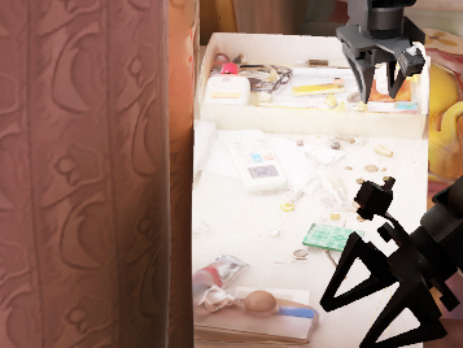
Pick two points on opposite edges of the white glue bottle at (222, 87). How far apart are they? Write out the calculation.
Real size ≈ 6.1 cm
Edges: (206, 86), (250, 89)
Size in the image = √((250 - 206)² + (89 - 86)²) = 44 px
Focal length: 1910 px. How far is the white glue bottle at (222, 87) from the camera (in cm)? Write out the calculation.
Depth = focal length × real size / size in the image = 1910 × 6.1 / 44 = 264.8 cm
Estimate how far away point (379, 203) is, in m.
1.786
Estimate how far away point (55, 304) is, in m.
1.680
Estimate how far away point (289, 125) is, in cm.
259.1
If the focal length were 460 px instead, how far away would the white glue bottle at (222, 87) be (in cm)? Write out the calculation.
Depth = focal length × real size / size in the image = 460 × 6.1 / 44 = 63.8 cm
